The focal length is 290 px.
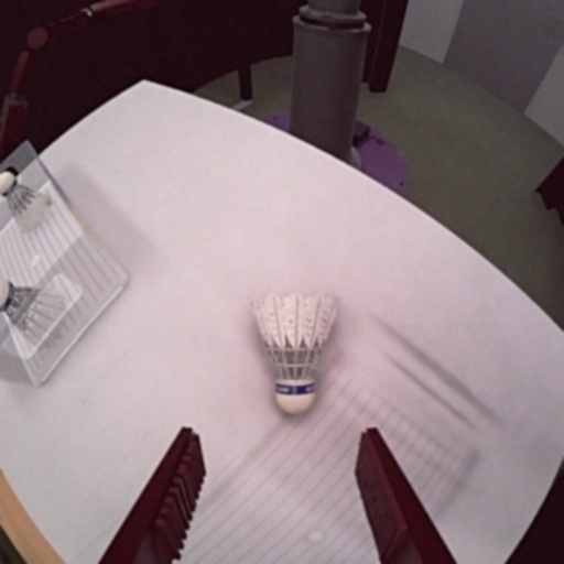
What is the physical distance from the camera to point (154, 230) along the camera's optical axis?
9.89 inches

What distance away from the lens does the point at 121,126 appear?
0.334 metres

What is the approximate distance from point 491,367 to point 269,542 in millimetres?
225

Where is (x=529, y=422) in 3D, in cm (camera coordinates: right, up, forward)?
(22.3, -12.6, 16.9)

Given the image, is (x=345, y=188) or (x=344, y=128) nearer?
(x=345, y=188)

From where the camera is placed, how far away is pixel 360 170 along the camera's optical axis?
77.1 centimetres

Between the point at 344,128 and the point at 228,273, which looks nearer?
the point at 228,273

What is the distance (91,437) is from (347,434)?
0.658ft

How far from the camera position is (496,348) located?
200mm

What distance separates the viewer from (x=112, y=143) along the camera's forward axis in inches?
12.44

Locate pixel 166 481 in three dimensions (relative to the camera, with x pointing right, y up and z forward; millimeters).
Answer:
(-31, -55, 61)

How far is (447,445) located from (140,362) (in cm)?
24.8

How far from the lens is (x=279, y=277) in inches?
9.06

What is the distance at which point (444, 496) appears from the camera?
15.3cm

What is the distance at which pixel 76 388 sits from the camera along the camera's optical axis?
18.9cm

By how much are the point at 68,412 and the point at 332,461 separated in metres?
0.217

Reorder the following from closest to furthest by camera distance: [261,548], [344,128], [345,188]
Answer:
[261,548] → [345,188] → [344,128]
